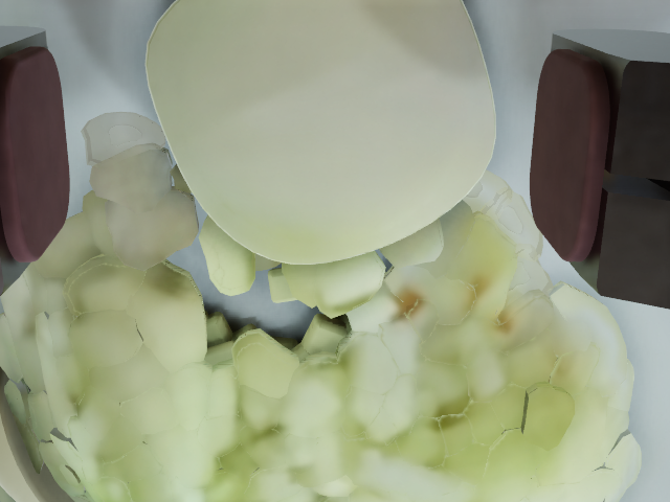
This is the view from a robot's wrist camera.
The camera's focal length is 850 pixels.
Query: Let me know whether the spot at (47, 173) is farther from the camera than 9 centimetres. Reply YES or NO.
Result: YES.
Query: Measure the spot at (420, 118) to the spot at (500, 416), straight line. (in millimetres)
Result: Around 73 millimetres.
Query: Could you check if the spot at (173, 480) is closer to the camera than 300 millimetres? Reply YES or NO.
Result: YES.
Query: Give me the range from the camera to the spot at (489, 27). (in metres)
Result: Around 0.188 metres.
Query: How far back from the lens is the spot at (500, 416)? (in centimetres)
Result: Around 19.7 centimetres.
